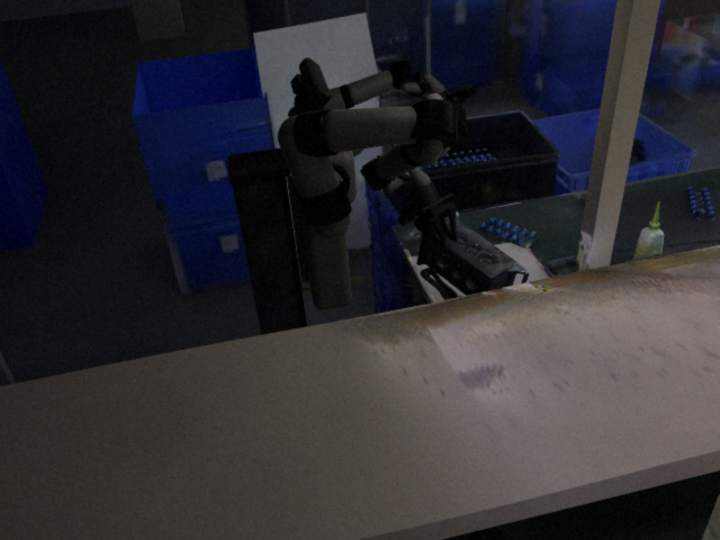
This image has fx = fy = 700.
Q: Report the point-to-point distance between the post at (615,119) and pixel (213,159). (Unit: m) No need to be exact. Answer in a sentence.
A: The post at (615,119) and pixel (213,159) are 2.0 metres apart.
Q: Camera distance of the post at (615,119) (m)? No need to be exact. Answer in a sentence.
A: The post at (615,119) has a depth from the camera of 1.1 metres.
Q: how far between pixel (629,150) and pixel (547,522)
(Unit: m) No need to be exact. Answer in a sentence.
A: The real-world distance between pixel (629,150) and pixel (547,522) is approximately 0.7 metres.
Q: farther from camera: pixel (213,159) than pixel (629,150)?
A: yes
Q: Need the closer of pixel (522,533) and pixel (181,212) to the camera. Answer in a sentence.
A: Pixel (522,533) and pixel (181,212) differ in depth, and the closer of them is pixel (522,533).
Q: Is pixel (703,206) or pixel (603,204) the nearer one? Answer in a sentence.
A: Of pixel (703,206) and pixel (603,204), the shallower in depth is pixel (603,204).
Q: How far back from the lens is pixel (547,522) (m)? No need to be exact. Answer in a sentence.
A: Pixel (547,522) lies at roughly 1.3 metres from the camera.
